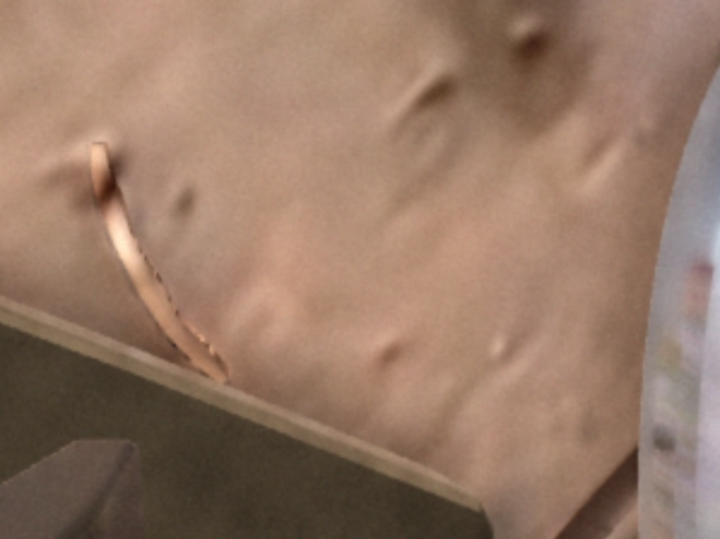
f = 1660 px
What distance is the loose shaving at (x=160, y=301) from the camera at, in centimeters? Relative to the camera, the loose shaving at (x=160, y=301) sits at a depth of 24.2 cm.
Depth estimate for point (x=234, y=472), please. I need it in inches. The depth of point (x=234, y=472) is 9.0 in.
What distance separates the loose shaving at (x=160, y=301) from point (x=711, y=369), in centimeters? The Euclidean distance from the loose shaving at (x=160, y=301) to point (x=711, y=369) measures 8.3 cm.
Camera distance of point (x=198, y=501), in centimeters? Point (x=198, y=501) has a depth from the camera of 22.7 cm.
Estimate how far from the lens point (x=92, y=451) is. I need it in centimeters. The camera is separated from point (x=92, y=451) by 10.7 cm.
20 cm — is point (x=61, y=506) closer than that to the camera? yes
